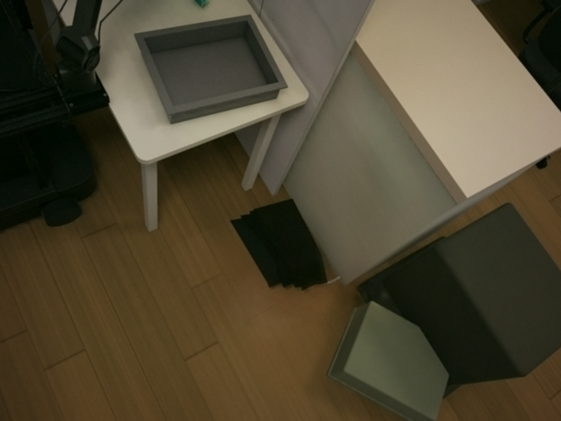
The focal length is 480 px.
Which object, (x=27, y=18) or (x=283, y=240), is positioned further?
(x=283, y=240)

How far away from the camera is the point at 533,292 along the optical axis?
1660mm

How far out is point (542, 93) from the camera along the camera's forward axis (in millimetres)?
1522

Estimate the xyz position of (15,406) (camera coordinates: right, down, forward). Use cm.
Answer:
(-92.9, 68.7, 170.2)

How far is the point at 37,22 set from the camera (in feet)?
7.70

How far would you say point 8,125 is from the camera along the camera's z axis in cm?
129.6

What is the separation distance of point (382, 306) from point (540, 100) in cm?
100.0

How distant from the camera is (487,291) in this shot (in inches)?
63.78

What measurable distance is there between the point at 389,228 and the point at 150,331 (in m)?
1.01

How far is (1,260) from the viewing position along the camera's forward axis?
1882 millimetres

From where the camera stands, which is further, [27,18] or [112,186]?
[112,186]

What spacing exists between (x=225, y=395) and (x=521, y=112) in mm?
1454

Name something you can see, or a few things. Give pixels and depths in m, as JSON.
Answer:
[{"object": "tub", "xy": [184, 56], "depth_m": 1.532}]

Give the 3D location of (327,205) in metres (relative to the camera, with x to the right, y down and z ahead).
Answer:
(0.198, -0.020, 1.993)

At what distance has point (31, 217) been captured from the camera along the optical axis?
74.82 inches

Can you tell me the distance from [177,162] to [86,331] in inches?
32.47

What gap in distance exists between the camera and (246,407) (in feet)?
6.13
